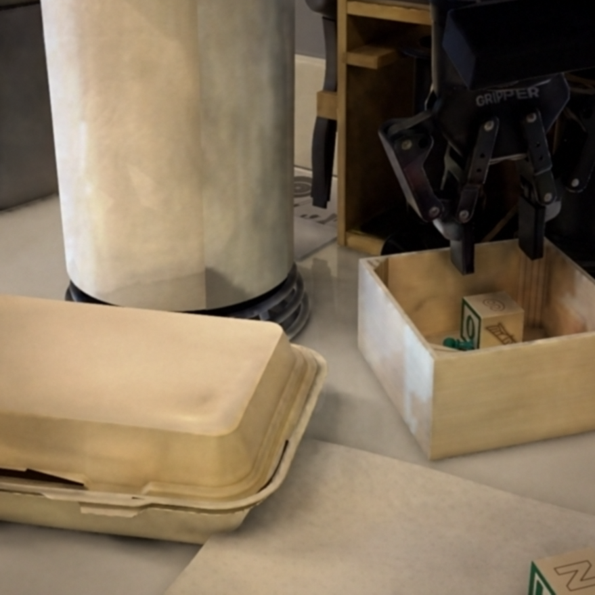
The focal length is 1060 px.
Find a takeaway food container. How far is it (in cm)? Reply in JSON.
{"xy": [114, 385], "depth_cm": 51.1}
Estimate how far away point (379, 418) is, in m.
0.613
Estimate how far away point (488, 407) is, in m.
0.572
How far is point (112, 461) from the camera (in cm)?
48.8
